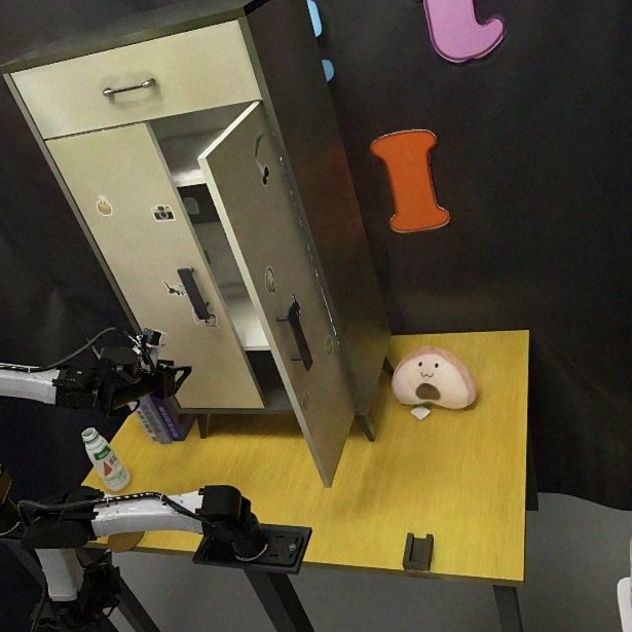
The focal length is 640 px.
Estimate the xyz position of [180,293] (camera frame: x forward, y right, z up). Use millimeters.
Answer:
(1516, -318, 53)

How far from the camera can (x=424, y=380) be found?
5.428 feet

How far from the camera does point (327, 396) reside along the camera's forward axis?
141.4cm

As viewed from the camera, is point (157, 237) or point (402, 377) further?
point (402, 377)

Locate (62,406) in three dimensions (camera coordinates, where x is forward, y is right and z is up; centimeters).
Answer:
(128.9, -50.2, -17.9)

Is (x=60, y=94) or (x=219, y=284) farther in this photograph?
(x=219, y=284)

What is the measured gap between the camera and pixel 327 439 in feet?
4.603

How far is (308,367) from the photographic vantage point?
48.73 inches

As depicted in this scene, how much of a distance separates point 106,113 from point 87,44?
0.431 feet

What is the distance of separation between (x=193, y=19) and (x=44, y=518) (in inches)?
36.85

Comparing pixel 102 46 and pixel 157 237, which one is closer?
pixel 102 46

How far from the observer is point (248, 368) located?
160.6 cm

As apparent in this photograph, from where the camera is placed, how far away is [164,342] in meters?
1.382

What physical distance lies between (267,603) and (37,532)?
480mm

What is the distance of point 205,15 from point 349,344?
751mm

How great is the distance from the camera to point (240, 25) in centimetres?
108.8

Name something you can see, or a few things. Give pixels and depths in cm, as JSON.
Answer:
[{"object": "pink smiling plush", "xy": [432, 378], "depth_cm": 164.5}, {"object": "white bottle", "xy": [100, 454], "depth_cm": 170.4}]

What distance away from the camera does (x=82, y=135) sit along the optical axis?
4.335 feet
